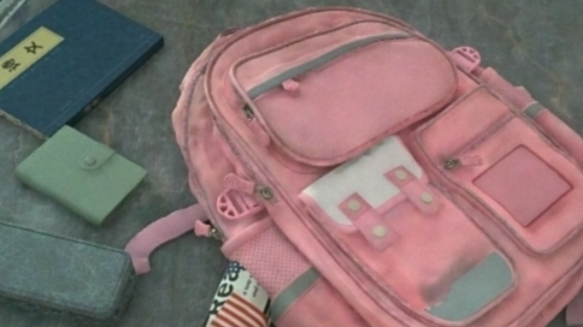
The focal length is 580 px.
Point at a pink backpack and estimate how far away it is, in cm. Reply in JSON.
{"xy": [455, 232], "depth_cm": 54.2}
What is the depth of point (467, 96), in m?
0.610
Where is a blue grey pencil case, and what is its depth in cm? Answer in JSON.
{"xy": [63, 285], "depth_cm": 48.7}
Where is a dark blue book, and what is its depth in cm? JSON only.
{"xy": [19, 79], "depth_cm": 61.1}
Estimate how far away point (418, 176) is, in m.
0.564
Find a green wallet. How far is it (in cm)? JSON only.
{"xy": [87, 180], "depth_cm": 56.3}
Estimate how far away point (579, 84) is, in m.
0.756
